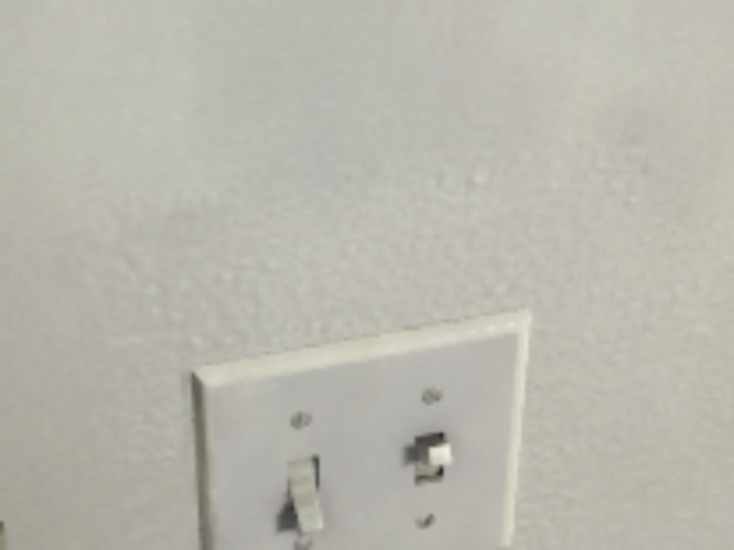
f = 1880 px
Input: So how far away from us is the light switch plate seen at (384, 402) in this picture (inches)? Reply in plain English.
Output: 25 inches from the camera.
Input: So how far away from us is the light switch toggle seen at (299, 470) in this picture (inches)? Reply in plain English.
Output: 25 inches from the camera.
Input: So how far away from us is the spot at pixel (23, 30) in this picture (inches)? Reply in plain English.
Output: 20 inches from the camera.
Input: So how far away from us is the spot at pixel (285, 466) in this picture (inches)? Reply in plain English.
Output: 25 inches from the camera.
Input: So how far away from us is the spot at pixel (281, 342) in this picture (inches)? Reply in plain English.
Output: 24 inches from the camera.
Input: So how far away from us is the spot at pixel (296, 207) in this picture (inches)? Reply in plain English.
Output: 23 inches from the camera.
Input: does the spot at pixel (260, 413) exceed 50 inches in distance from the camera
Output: No.
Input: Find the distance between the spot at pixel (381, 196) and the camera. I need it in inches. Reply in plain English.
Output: It's about 23 inches away.
